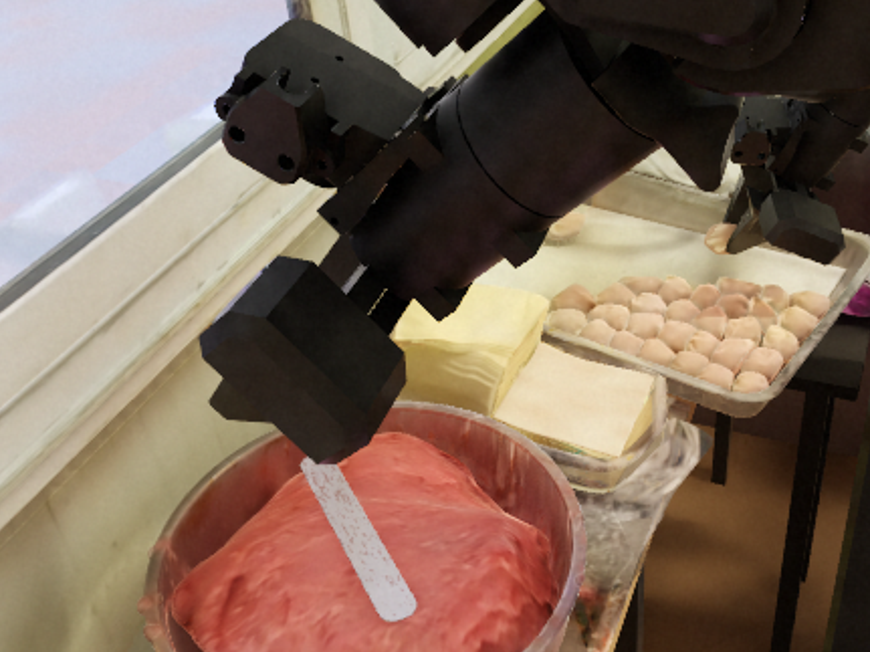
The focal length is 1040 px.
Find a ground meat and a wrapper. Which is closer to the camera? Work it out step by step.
Ground meat: at (257, 598), depth ≈ 55.6 cm
Wrapper: at (576, 398), depth ≈ 74.8 cm
Compare the depths: 55.6 < 74.8
Answer: ground meat
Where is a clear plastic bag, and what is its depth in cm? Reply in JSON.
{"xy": [650, 455], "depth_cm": 72.7}
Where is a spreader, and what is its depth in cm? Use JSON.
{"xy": [370, 546], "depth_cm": 56.3}
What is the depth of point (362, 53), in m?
0.378
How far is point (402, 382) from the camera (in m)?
0.356
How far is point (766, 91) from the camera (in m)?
0.284
